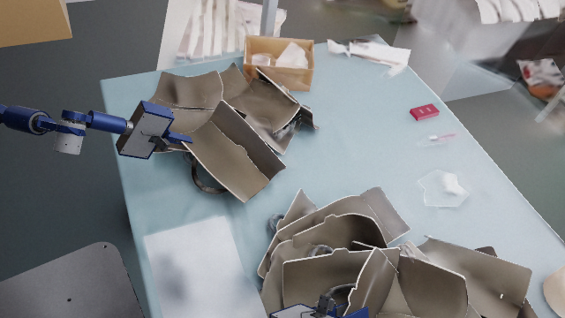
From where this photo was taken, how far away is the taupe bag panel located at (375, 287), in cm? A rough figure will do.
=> 88
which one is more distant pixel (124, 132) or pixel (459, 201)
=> pixel (459, 201)
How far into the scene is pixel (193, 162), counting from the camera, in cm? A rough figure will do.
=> 113
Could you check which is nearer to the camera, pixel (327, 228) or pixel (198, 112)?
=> pixel (327, 228)
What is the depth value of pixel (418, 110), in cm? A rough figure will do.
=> 145
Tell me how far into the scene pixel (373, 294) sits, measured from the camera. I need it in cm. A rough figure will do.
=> 88
